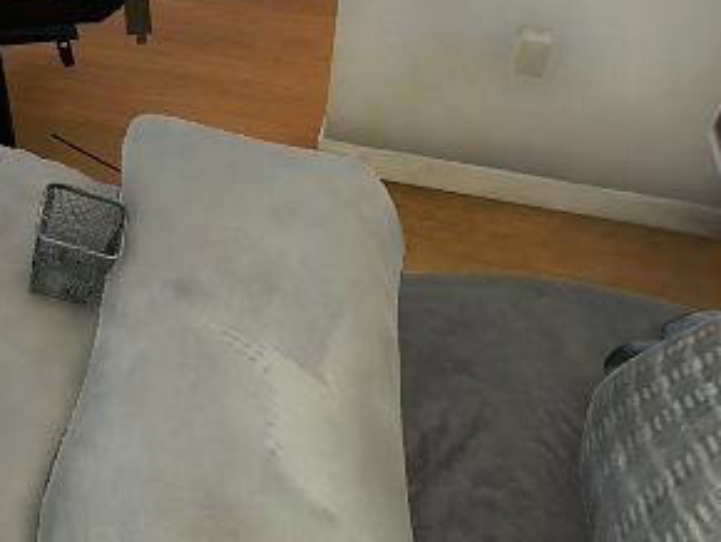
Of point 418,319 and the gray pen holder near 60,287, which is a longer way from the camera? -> point 418,319
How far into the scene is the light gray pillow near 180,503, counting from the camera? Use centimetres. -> about 81.1 cm
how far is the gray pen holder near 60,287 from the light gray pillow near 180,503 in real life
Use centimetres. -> about 38.5 cm
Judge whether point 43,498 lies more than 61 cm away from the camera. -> yes
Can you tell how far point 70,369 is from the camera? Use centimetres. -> about 99.5 cm
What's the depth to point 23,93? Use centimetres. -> about 269.8 cm
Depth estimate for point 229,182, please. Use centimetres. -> about 109.7 cm
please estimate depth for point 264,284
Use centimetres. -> about 99.3 cm
